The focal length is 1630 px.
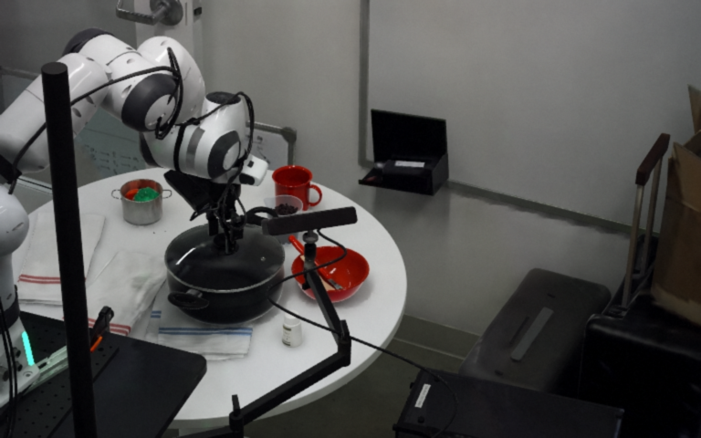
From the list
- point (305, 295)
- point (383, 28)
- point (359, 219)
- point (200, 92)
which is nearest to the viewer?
point (200, 92)

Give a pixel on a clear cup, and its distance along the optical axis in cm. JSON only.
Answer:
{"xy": [275, 200], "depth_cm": 355.8}

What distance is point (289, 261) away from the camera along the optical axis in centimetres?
350.1

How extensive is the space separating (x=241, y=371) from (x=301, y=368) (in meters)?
0.119

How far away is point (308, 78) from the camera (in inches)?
161.37

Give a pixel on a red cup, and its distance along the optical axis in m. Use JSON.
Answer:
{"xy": [297, 186], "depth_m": 3.598}

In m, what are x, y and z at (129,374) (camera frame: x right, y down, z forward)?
(-0.385, 0.271, 2.829)

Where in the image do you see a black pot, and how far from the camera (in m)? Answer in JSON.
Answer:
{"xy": [231, 303], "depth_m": 3.247}

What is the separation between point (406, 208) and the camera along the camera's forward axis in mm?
4174

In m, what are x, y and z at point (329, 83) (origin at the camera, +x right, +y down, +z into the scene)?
(-0.052, -0.340, 4.078)

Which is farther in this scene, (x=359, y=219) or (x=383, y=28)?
(x=383, y=28)

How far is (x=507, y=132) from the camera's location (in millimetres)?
3907

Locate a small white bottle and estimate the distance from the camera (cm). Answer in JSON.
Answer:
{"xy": [294, 336], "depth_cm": 324.0}

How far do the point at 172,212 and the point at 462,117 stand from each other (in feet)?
2.509

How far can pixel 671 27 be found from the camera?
11.740 feet

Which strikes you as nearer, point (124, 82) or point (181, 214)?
point (124, 82)

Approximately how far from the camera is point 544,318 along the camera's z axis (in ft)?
12.682

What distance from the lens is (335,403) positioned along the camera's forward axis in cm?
418.4

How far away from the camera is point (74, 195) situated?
7.381ft

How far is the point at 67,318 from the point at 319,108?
6.069 ft

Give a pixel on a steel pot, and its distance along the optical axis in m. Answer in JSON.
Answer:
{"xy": [134, 213], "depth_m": 3.586}

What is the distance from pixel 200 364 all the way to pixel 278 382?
0.339 m
